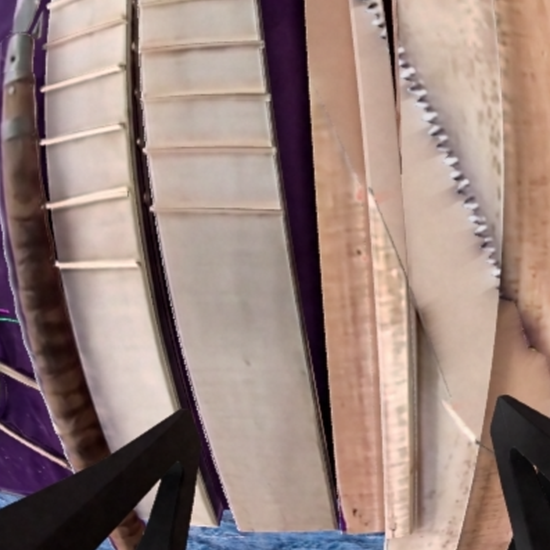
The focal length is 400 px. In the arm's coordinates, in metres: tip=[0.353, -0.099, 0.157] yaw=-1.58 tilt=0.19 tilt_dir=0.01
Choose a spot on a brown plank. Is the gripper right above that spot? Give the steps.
Brown plank: at (362, 255)
Spot straight below the gripper: (340, 302)
Offset right in the picture ≈ 0.012 m
Offset up in the picture ≈ 0.024 m
Picture right, in the arm's axes = (cos(yaw), sin(yaw)) = (cos(-1.58), sin(-1.58)) = (-0.009, -1.000)
Picture up, in the arm's axes = (-sin(yaw), cos(yaw)) = (1.000, -0.009)
Move = offset right × picture right + offset up × picture up = 0.012 × (-0.009, -1.000) + 0.024 × (1.000, -0.009) = (0.024, -0.012) m
Goal = tip + move = (0.353, -0.099) + (0.024, -0.012) = (0.377, -0.111) m
Length of the move = √(0.024² + (-0.012)²) = 0.027 m
Lined up (within 0.02 m)? 0.027 ≥ 0.02, so no
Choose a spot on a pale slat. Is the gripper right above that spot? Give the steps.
Pale slat: at (193, 187)
Spot straight below the gripper: (340, 302)
Offset right in the picture ≈ -0.074 m
Offset up in the picture ≈ 0.065 m
Picture right, in the arm's axes = (cos(yaw), sin(yaw)) = (cos(-1.58), sin(-1.58)) = (-0.009, -1.000)
Picture up, in the arm's axes = (-sin(yaw), cos(yaw)) = (1.000, -0.009)
Move = offset right × picture right + offset up × picture up = -0.074 × (-0.009, -1.000) + 0.065 × (1.000, -0.009) = (0.066, 0.073) m
Goal = tip + move = (0.353, -0.099) + (0.066, 0.073) = (0.419, -0.026) m
Length of the move = √(0.066² + 0.073²) = 0.098 m
Lined up (within 0.02 m)? 0.098 ≥ 0.02, so no
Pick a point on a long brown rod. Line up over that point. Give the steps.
Long brown rod: at (22, 258)
Spot straight below the gripper: (340, 302)
Offset right in the picture ≈ -0.184 m
Offset up in the picture ≈ 0.038 m
Picture right, in the arm's axes = (cos(yaw), sin(yaw)) = (cos(-1.58), sin(-1.58)) = (-0.009, -1.000)
Picture up, in the arm's axes = (-sin(yaw), cos(yaw)) = (1.000, -0.009)
Move = offset right × picture right + offset up × picture up = -0.184 × (-0.009, -1.000) + 0.038 × (1.000, -0.009) = (0.040, 0.184) m
Goal = tip + move = (0.353, -0.099) + (0.040, 0.184) = (0.393, 0.085) m
Length of the move = √(0.040² + 0.184²) = 0.188 m
Lined up to begin with (within 0.02 m)? 0.188 ≥ 0.02, so no
